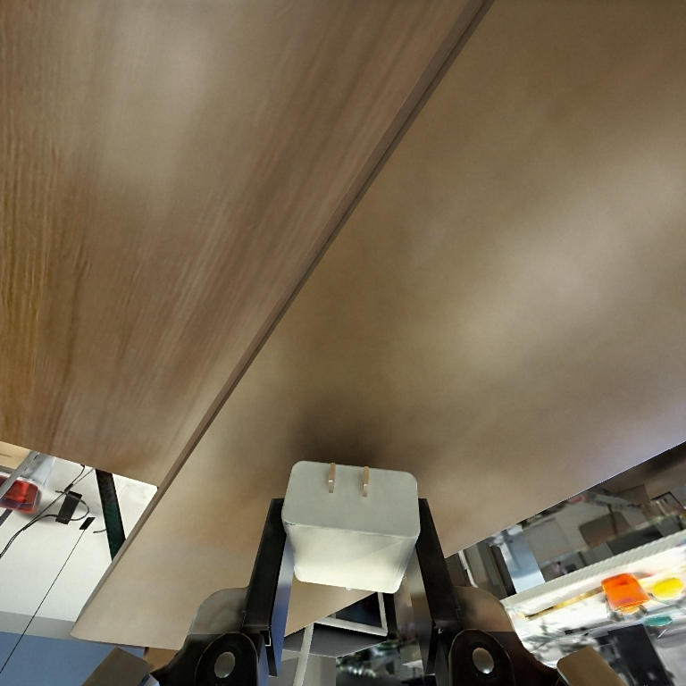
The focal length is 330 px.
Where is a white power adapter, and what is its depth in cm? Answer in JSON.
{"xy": [347, 519], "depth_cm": 9.0}
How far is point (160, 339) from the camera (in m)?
0.246
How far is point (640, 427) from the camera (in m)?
0.113
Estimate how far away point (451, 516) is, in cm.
15.0
